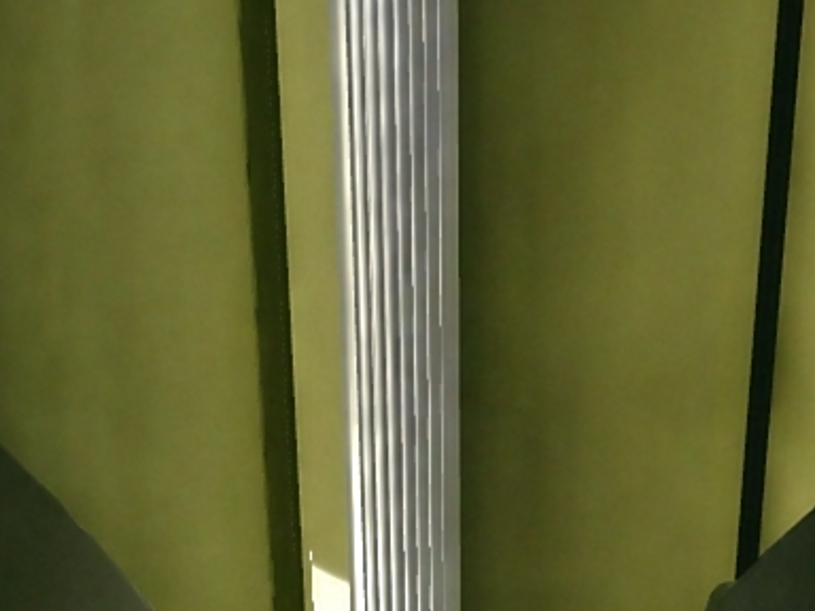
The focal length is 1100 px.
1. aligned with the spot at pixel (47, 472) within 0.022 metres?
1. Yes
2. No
2
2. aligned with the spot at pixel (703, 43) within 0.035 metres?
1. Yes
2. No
2
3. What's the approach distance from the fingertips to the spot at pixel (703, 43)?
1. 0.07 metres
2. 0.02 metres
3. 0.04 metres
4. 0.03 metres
3
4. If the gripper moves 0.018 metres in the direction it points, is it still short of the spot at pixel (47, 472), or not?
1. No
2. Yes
2
